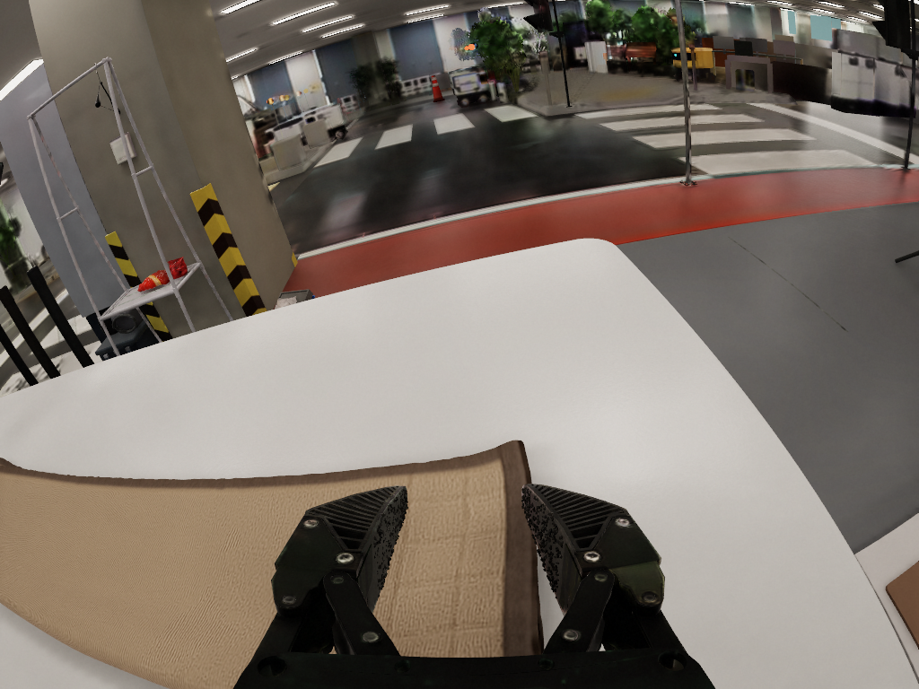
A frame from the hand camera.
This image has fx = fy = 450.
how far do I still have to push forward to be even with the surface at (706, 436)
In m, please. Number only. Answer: 0.068
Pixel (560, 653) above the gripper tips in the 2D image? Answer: no
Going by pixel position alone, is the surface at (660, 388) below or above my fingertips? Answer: above
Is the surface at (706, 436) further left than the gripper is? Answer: no
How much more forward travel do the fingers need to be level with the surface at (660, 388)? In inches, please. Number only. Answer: 4.5
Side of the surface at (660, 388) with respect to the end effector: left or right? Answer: right
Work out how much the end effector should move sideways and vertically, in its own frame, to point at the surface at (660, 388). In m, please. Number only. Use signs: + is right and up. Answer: [0.145, 0.021]
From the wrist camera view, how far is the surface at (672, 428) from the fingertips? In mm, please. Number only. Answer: 163
